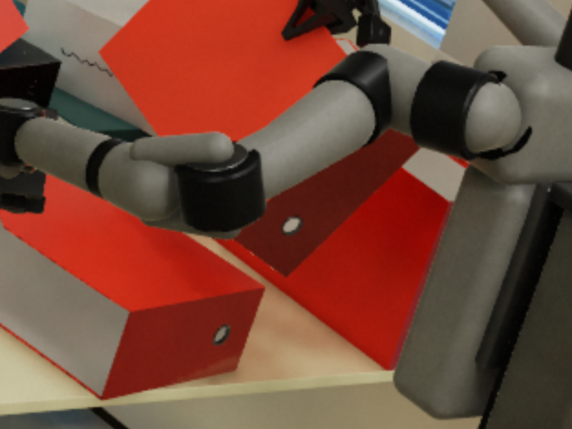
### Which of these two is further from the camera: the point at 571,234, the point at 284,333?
point at 284,333

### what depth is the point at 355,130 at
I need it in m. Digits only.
3.48

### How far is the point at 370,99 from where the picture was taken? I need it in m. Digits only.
3.50

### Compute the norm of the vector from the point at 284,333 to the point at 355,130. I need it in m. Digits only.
0.76

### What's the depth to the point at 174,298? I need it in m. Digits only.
3.88

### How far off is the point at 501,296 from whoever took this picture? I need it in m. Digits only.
3.61

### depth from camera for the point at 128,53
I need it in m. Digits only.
4.14

